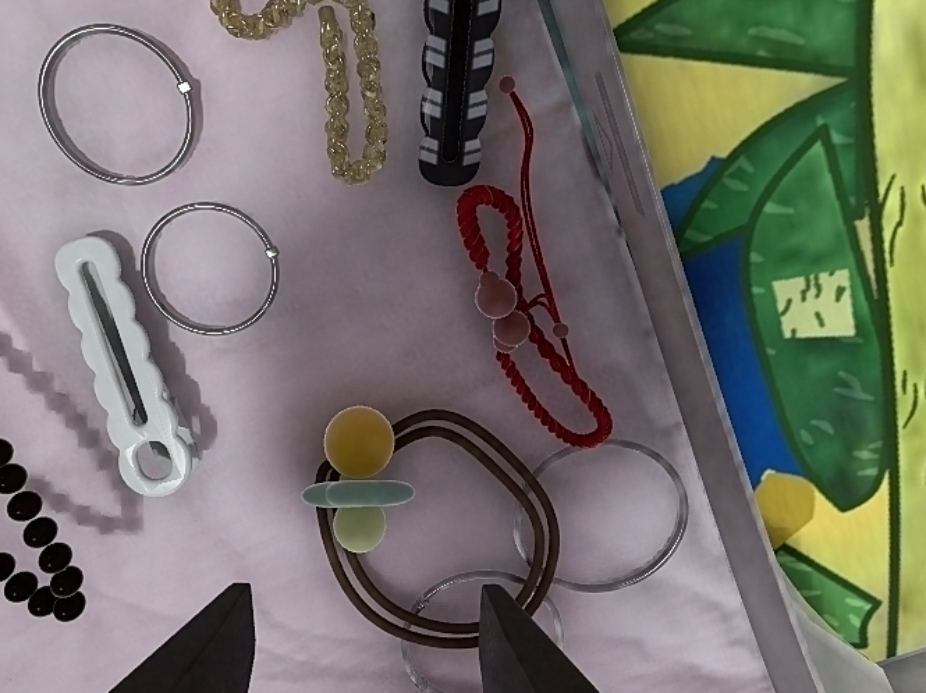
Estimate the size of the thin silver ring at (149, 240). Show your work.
True size ≈ 3.1 cm
Edges: (140, 268), (279, 268)
Size in the image = 279 - 140 = 139 px
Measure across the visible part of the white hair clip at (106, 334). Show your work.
True size ≈ 5.9 cm
Edges: (68, 242), (172, 492)
Size in the image = √((172 - 68)² + (492 - 242)²) = 271 px
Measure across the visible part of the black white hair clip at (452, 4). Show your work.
True size ≈ 1.5 cm
Edges: (423, 3), (501, 6)
Size in the image = √((501 - 423)² + (6 - 3)²) = 78 px
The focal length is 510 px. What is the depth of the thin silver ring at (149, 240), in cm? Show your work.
Depth = focal length × true size / size in the image = 510 × 3.1 / 139 = 11.4 cm
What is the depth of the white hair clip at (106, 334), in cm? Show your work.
Depth = focal length × true size / size in the image = 510 × 5.9 / 271 = 11.1 cm
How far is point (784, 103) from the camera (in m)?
0.102
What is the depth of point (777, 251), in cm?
10.8
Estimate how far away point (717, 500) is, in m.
0.121
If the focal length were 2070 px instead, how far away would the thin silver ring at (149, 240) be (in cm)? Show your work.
Depth = focal length × true size / size in the image = 2070 × 3.1 / 139 = 46.2 cm
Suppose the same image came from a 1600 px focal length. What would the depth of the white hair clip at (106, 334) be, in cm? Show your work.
Depth = focal length × true size / size in the image = 1600 × 5.9 / 271 = 34.8 cm
